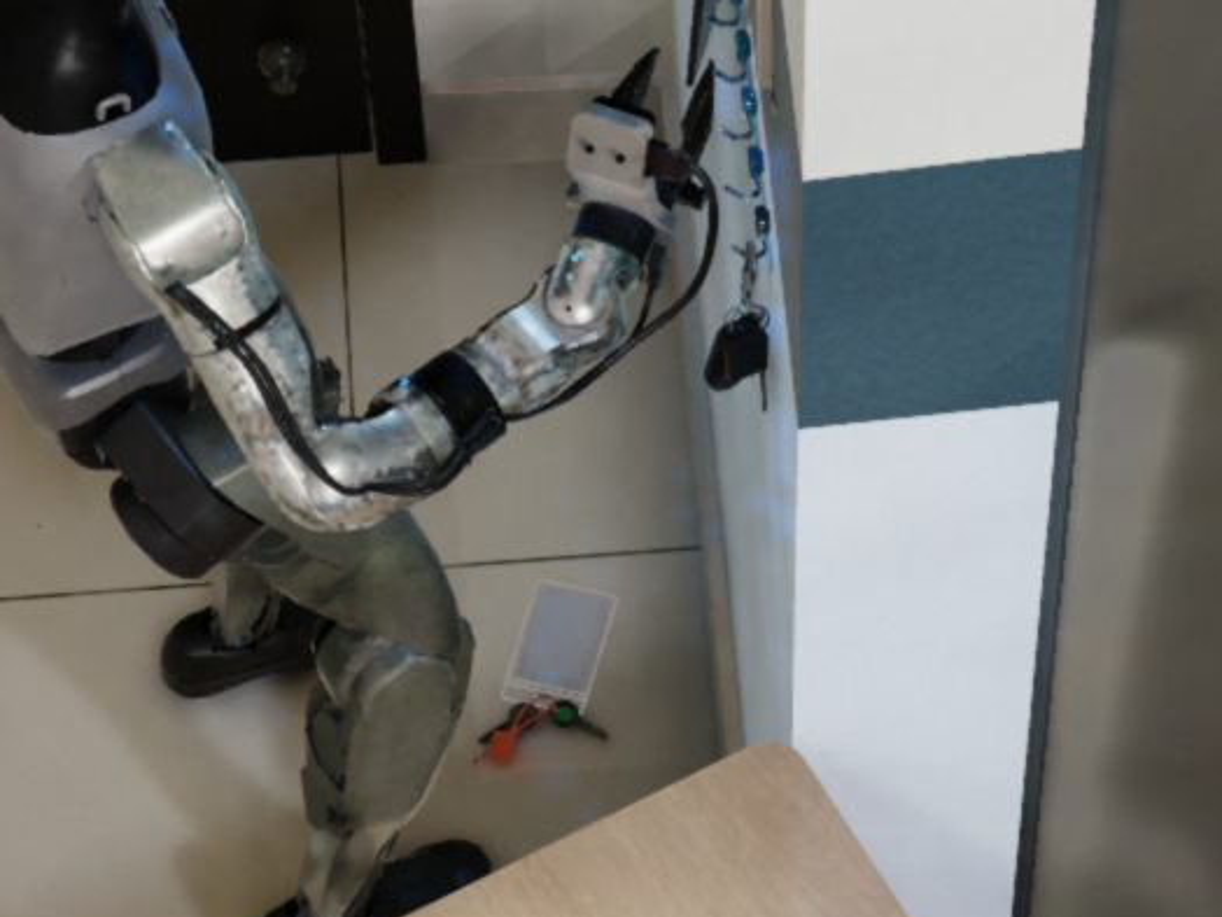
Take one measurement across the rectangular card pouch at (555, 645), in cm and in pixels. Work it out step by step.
Real size: about 6.8 cm
Edges: (520, 635), (599, 659)
Apparent size = sqrt((599 - 520)^2 + (659 - 635)^2) = 83 px
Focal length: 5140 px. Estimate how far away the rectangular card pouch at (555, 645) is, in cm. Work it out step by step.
Distance from the camera = focal length * real size / apparent size = 5140 * 6.8 / 83 = 421.1 cm
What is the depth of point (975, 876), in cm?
339.6
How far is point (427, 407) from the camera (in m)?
3.134
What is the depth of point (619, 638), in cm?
412.1
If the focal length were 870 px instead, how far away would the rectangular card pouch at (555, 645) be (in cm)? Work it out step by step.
Distance from the camera = focal length * real size / apparent size = 870 * 6.8 / 83 = 71.3 cm
